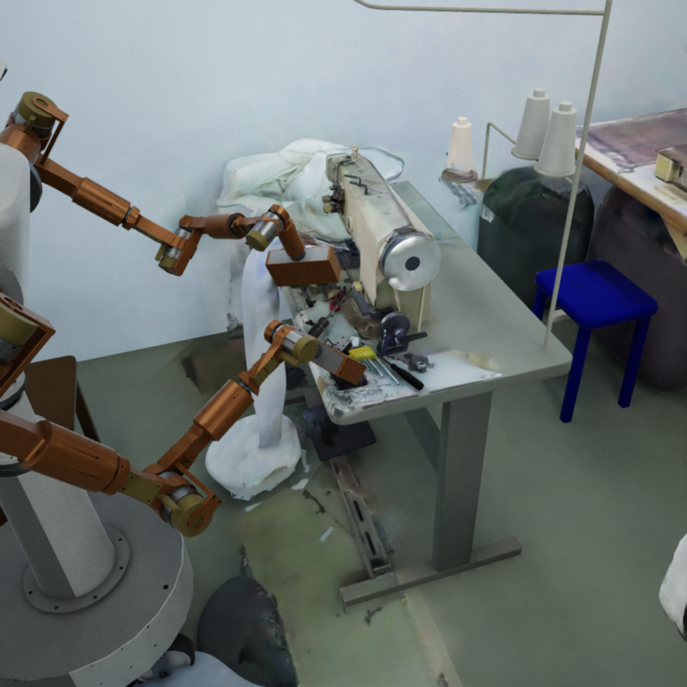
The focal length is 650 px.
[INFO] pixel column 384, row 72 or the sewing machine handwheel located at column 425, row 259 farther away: pixel column 384, row 72
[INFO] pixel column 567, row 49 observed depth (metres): 2.67
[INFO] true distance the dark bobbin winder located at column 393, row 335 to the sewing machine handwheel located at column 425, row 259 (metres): 0.18
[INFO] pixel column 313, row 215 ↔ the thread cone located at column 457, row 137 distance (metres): 0.59
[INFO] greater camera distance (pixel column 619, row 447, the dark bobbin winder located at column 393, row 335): pixel column 619, row 447
